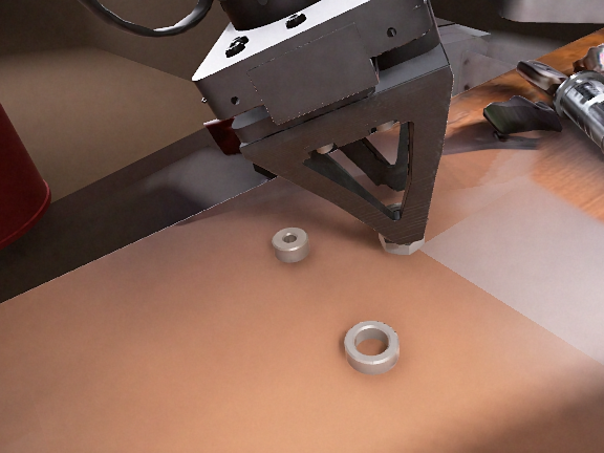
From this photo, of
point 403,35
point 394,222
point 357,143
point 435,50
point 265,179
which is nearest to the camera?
point 403,35

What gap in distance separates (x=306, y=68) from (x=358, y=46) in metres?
0.01

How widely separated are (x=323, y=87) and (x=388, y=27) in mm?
22

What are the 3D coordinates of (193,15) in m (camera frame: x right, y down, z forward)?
(-0.039, -0.076, 0.176)

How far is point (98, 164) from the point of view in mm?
1987

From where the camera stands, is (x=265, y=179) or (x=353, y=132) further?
(x=265, y=179)

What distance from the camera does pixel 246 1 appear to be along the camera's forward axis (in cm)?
14.2

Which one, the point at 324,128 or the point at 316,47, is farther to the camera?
the point at 324,128

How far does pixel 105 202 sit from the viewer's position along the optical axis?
1.75 m

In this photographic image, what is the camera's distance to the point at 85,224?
65.10 inches

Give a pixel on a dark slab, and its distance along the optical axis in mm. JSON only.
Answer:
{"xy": [542, 119], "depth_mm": 276}

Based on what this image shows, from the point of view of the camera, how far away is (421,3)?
115mm

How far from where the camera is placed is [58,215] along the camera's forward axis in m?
1.72

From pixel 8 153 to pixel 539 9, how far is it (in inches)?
70.56

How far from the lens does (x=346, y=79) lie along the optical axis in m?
0.13

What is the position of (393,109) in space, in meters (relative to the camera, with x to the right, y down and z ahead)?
(0.027, -0.034, 0.142)

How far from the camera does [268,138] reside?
0.495 ft

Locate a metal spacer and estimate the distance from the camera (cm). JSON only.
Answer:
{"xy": [358, 359], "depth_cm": 16.8}

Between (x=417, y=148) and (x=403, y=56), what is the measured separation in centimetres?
3.0
